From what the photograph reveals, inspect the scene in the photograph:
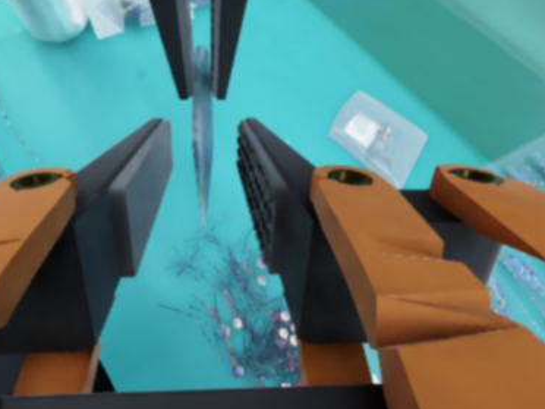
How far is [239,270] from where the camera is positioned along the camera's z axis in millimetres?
201

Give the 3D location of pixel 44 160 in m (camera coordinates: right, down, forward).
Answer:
(-0.181, -0.035, 0.180)

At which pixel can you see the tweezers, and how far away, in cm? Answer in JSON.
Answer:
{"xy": [198, 96], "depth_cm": 12.2}

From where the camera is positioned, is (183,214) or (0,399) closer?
(0,399)

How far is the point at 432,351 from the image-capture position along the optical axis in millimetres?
20

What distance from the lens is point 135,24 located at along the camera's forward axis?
8.46 inches

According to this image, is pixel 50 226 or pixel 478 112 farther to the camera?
pixel 478 112

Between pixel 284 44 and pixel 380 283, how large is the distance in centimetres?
28.0

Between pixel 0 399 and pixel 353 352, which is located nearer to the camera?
pixel 0 399

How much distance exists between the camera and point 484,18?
31.8 cm

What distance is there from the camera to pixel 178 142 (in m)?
0.209

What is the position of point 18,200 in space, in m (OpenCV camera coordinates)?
(-0.031, -0.001, 0.028)

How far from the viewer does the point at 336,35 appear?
10.55 inches

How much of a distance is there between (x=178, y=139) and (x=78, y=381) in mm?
195

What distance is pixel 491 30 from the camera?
31.6 cm

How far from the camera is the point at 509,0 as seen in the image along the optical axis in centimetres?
33.3

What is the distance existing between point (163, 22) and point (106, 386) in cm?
46.7

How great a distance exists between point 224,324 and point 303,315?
16.2 centimetres
